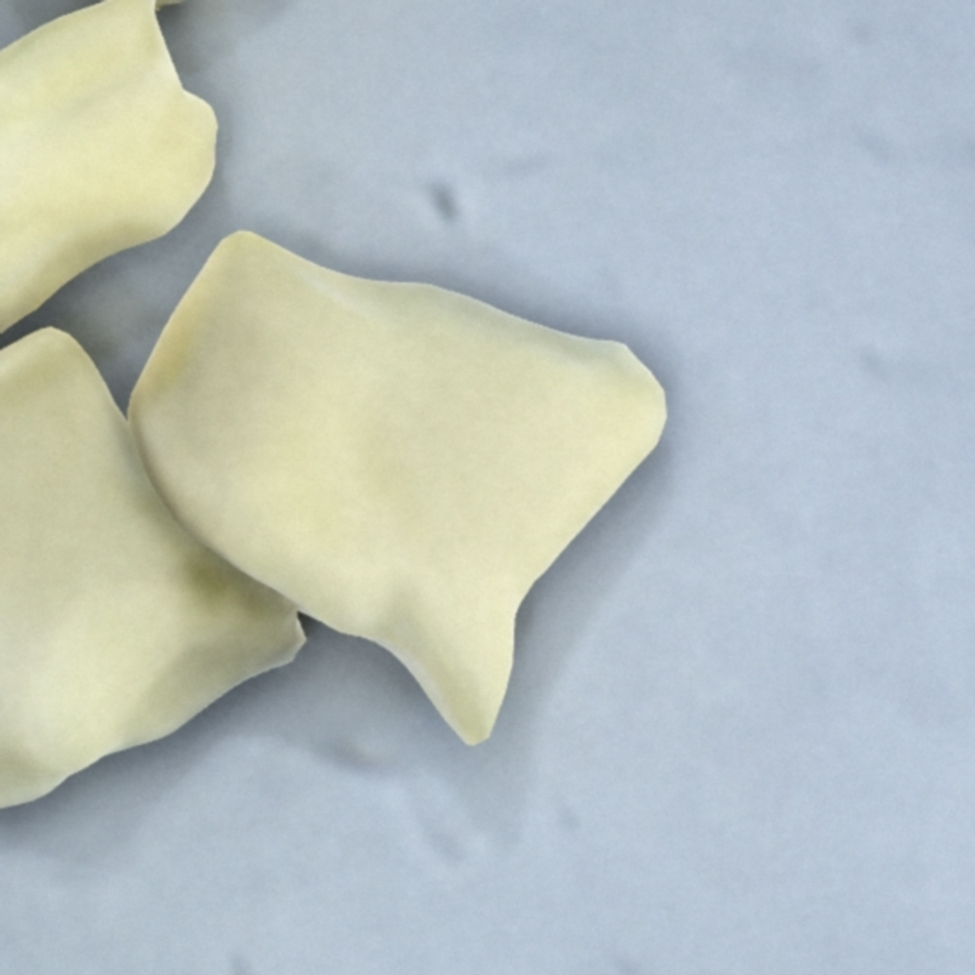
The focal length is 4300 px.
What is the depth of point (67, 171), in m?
0.603
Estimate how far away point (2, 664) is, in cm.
58.4
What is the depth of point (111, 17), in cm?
60.7
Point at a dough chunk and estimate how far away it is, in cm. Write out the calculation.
Location: (385, 465)
Edges: (165, 326), (560, 552)
Apparent span = sqrt((560 - 165)^2 + (552 - 326)^2) = 455 px
True span: about 6.3 cm
Depth = focal length * true span / apparent span = 4300 * 6.3 / 455 = 59.5 cm
